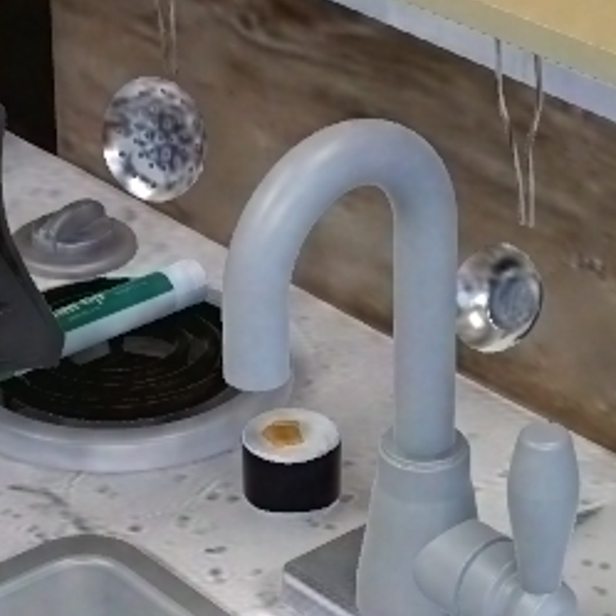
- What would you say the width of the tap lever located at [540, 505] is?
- 2.1 cm
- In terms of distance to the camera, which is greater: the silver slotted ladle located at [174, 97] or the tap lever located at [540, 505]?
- the silver slotted ladle
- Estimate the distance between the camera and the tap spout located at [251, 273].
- 76.8 cm
